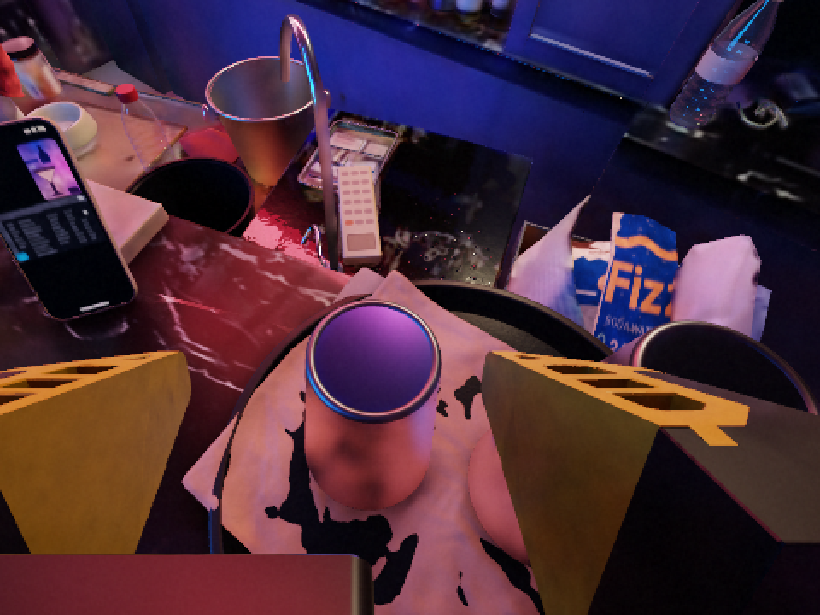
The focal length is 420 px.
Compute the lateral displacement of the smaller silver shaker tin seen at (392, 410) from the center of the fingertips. right by 2.0 cm
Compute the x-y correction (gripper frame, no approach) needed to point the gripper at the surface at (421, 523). right by 4.9 cm; down by 17.5 cm
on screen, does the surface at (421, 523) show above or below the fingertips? below
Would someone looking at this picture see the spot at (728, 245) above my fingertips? yes
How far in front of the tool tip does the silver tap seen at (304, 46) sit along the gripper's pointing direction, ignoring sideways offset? 22.8 cm
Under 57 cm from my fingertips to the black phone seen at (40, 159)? yes
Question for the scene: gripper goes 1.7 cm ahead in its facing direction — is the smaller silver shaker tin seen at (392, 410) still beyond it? yes
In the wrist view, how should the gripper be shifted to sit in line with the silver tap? left by 2.7 cm; up by 10.5 cm
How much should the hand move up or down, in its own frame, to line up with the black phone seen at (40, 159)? up by 3.5 cm
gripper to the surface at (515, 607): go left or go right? right
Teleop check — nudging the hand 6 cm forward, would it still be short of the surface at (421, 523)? yes
